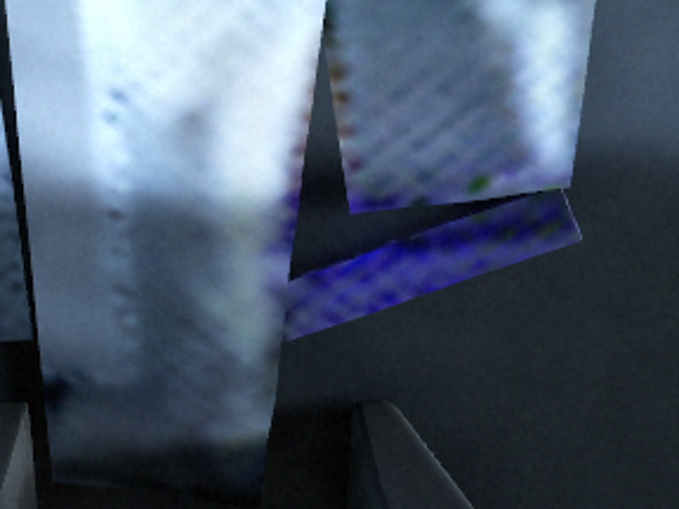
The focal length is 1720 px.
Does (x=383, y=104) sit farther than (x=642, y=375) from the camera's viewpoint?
No

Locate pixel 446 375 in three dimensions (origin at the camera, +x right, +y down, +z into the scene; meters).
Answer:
(0.008, 0.010, 0.135)

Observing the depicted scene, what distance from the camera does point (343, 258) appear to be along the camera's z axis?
0.13 metres

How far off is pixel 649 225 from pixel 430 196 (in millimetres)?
18

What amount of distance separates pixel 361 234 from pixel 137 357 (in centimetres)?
1.9

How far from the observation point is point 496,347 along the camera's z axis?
13.4 centimetres

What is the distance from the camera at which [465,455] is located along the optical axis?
5.53 inches

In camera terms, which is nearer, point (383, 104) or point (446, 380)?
point (383, 104)

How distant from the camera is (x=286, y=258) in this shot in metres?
0.12

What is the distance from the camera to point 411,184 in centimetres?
12.0

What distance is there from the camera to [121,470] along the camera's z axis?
13.5 cm

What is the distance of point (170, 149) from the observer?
0.12 meters

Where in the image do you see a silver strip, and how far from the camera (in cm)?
(208, 50), 10.9 cm

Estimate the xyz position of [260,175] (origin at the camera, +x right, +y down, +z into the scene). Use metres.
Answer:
(-0.005, -0.005, 0.116)

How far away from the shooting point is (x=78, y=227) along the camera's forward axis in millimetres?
120

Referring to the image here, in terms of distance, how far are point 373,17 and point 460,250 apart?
2.2cm
